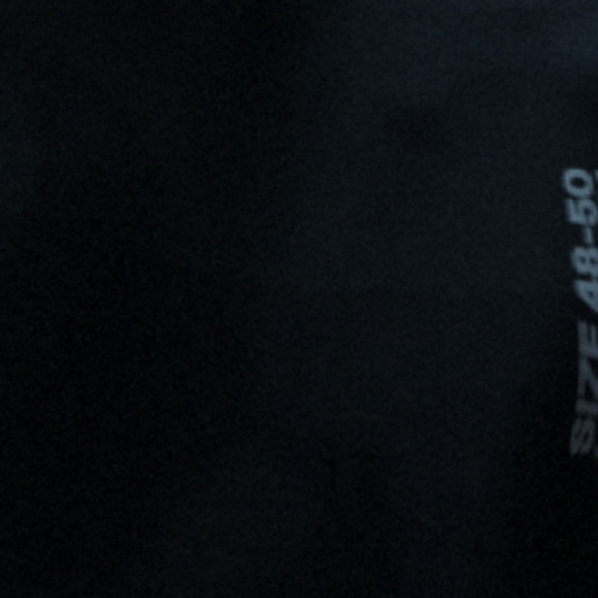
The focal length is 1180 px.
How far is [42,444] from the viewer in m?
0.15

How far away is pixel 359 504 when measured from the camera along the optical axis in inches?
6.76

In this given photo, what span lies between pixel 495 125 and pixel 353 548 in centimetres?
8.5

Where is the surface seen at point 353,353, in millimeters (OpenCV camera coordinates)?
(8, 9, 183)

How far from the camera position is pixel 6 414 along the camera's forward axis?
15.3 cm

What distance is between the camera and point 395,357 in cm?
18.4

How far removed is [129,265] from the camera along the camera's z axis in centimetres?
17.6

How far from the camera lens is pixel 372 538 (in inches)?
6.71

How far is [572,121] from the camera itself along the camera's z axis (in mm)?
220

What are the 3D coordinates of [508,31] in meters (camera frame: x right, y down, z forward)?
(0.038, -0.049, 0.229)

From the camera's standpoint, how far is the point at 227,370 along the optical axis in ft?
0.58

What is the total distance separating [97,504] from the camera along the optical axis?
158 millimetres

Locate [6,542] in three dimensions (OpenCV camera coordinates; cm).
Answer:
(-3.8, 3.1, 14.8)
